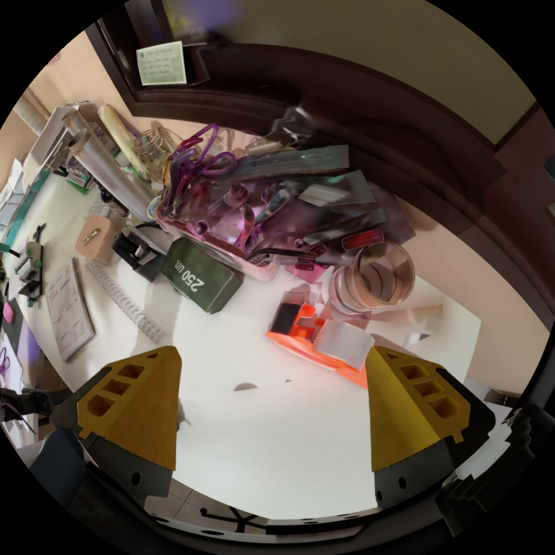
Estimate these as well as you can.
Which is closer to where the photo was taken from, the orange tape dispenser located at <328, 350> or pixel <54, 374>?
the orange tape dispenser located at <328, 350>
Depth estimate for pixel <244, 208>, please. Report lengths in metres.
0.193 m
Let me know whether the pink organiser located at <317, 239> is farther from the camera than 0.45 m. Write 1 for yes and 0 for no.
0
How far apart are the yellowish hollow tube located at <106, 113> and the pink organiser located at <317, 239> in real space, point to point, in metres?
0.505 m
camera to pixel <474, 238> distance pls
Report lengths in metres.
0.196 m
